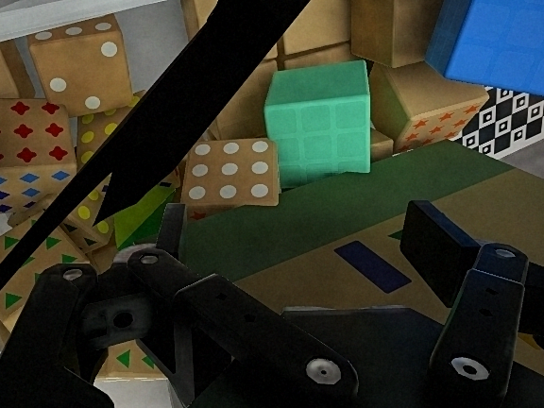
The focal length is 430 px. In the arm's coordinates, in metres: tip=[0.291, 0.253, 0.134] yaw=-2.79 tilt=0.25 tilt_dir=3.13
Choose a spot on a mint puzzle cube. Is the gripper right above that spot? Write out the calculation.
Mint puzzle cube: at (314, 112)
Where the gripper would land: (185, 82)
Error right in the picture ~ 0.048 m
Error up in the picture ~ 0.013 m (measured in the arm's xy plane; from this camera angle, the point appears below the landing spot)
Picture right, in the arm's axes = (cos(yaw), sin(yaw)) = (cos(-2.79), sin(-2.79)) = (-0.939, -0.344)
Picture up, in the arm's axes = (-sin(yaw), cos(yaw)) = (0.344, -0.939)
Move = error right * picture right + error up * picture up = 0.048 * (-0.939, -0.344) + 0.013 * (0.344, -0.939) = (-0.041, -0.029) m
New position = tip + move = (0.291, 0.253) + (-0.041, -0.029) = (0.250, 0.224) m
Distance to move = sqrt((-0.041)**2 + (-0.029)**2) = 0.050 m
Lined up (within 0.02 m)? 0.050 >= 0.02, so no
